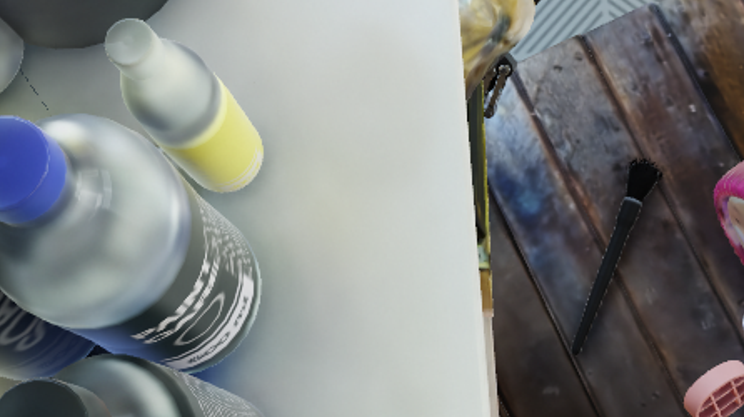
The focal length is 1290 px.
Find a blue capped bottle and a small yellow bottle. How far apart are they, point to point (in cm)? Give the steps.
Blue capped bottle: at (189, 292), depth ≈ 53.8 cm
Small yellow bottle: at (197, 134), depth ≈ 57.2 cm
Gap across the image ≈ 7.0 cm
Depth gap = 57.2 - 53.8 = 3.4 cm
Distance = √(gap across the image² + depth gap²) = √(7.0² + 3.4²) = 7.8 cm
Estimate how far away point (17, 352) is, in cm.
59.5
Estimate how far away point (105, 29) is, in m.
0.684
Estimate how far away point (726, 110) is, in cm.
128.4
